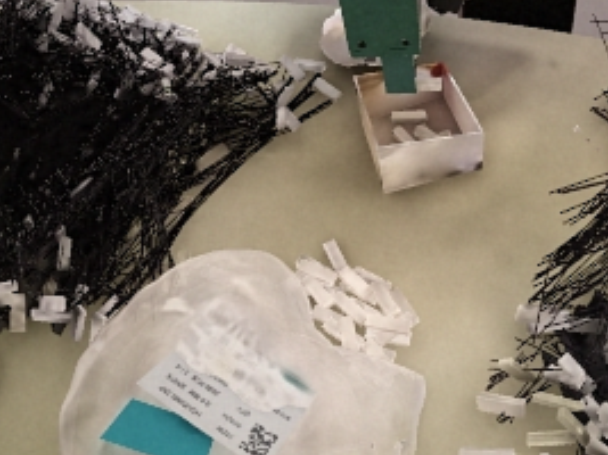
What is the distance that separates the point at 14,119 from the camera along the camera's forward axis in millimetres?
535

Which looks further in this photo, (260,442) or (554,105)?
(554,105)

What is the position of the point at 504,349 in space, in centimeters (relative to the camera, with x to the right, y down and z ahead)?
(14.1, 8.8, 38.0)

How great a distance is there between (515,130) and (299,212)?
209 mm

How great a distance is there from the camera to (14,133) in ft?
1.75

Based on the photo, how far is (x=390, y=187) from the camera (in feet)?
1.55

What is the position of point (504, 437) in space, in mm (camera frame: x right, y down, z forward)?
(132, 143, 346)

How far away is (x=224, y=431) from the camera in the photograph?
0.32 meters

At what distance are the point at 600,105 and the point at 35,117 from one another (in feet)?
1.89

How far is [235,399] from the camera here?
33.9 centimetres

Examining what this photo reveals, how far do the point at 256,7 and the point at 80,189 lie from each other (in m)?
0.32

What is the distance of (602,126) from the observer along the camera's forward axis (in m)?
0.47

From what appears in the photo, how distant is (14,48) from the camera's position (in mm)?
547

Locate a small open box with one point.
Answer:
(467, 144)

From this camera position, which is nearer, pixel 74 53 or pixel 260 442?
pixel 260 442

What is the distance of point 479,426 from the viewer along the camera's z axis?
355 mm

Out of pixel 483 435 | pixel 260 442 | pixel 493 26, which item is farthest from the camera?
pixel 493 26

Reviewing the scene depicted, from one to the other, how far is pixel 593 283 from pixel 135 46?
0.55m
